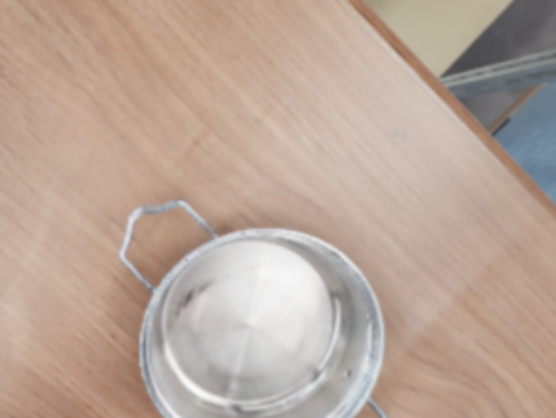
Tell me if pixel (452, 36) is beyond 1 metre from the camera.
A: Yes
B: No
Answer:
B
Give me the direct distance from pixel (515, 398) to the silver metal vessel at (278, 379).
A: 0.118 metres
B: 0.340 metres
C: 0.579 metres
D: 0.200 metres
Answer:
A
Which is further off, pixel (515, 398) or pixel (89, 167)?
A: pixel (515, 398)
B: pixel (89, 167)
Answer:
A
Report the point-to-point distance between pixel (392, 152) and pixel (452, 36).
A: 0.577 metres
B: 0.268 metres
Answer:
A
please estimate depth for the silver metal vessel at (278, 379)
A: 0.238 metres
B: 0.033 metres
C: 0.124 metres
D: 0.064 metres
Answer:
A
How long would a straight line from pixel (89, 167) to pixel (417, 74) be?
A: 0.067 metres
B: 0.146 metres
Answer:
B
